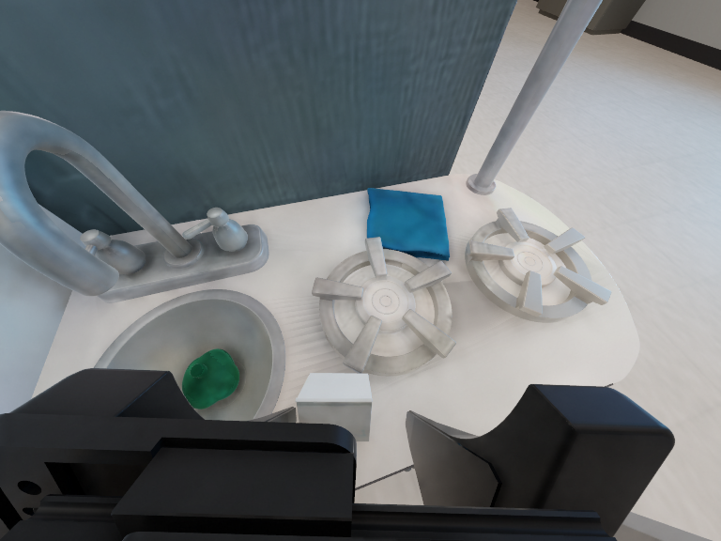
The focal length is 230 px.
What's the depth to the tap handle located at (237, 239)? 23.4 cm
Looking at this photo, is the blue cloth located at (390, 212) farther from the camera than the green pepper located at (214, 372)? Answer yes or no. yes
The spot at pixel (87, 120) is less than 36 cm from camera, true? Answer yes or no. yes
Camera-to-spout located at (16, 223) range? 9.9 cm
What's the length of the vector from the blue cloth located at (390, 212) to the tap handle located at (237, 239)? 17.8 cm
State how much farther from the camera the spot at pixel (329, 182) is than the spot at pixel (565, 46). 11.5 cm
